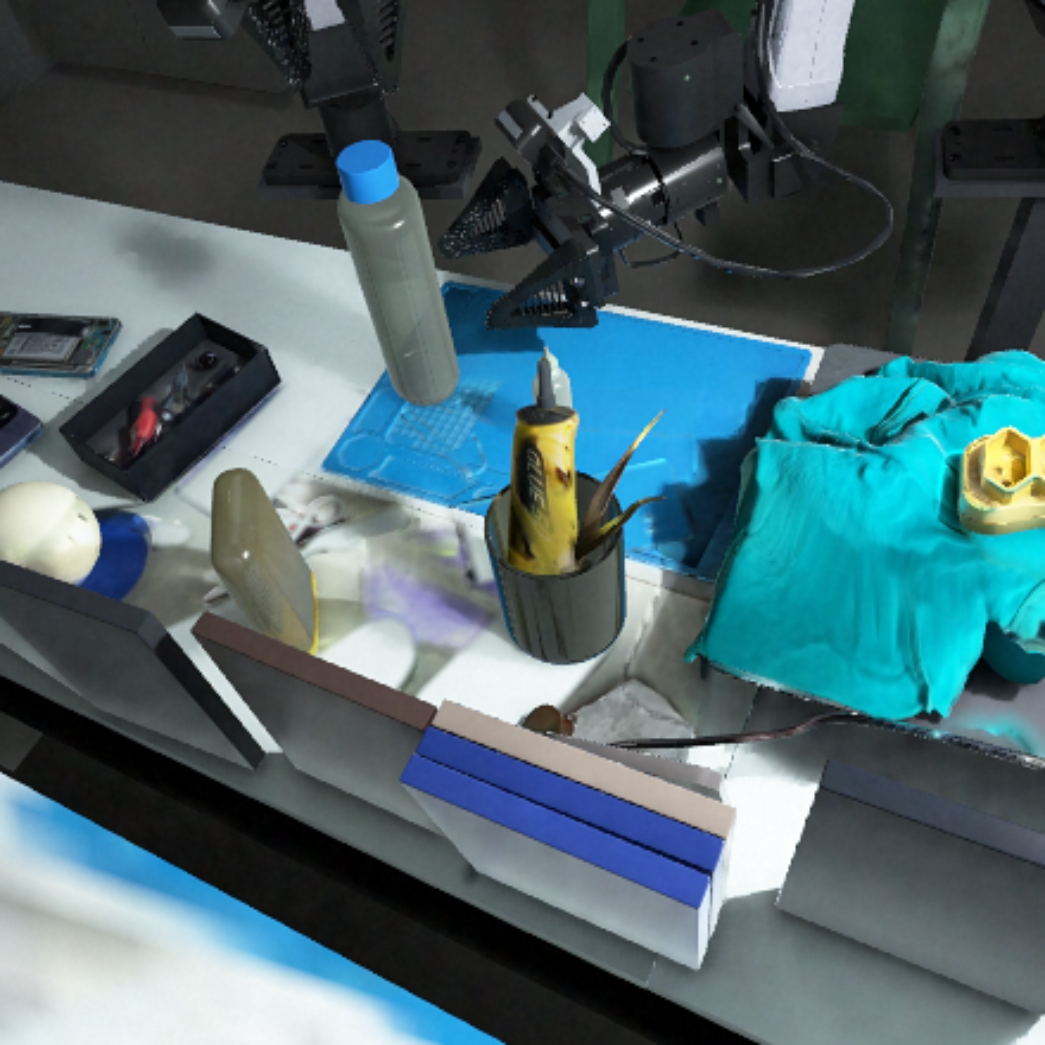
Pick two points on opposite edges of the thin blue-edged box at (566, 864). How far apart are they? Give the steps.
Actual span: about 13.6 cm
Edges: (415, 800), (707, 925)
Span in pixels = sqrt((707 - 415)^2 + (925 - 800)^2) = 318 px
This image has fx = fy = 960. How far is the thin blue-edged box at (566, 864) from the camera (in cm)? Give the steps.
Distance from the camera = focal length * actual span / span in pixels = 960 * 13.6 / 318 = 41.1 cm
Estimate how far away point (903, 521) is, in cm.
50.8
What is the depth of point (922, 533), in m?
0.503
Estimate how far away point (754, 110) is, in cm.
69.5
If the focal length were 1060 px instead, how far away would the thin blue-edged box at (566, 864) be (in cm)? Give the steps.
Distance from the camera = focal length * actual span / span in pixels = 1060 * 13.6 / 318 = 45.3 cm
